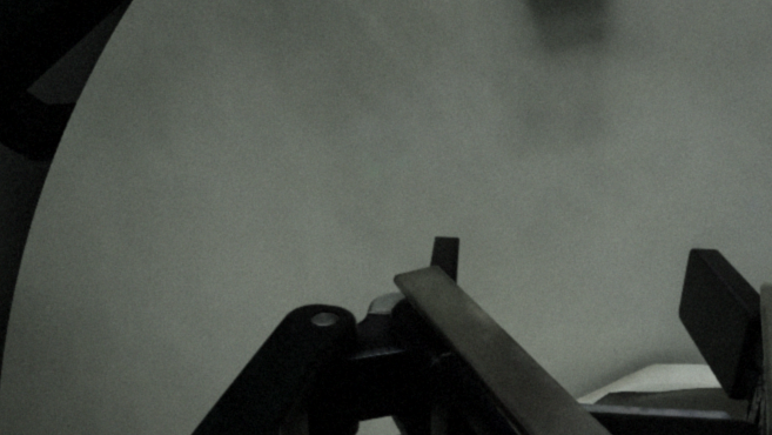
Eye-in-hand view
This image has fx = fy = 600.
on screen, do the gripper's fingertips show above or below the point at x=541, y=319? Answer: above
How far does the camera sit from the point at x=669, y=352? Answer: 299 mm
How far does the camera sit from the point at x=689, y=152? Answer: 299 mm
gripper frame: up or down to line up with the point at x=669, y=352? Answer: down
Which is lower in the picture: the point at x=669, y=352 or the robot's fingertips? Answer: the point at x=669, y=352
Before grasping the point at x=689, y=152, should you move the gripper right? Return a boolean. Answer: true
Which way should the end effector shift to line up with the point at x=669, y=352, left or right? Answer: right
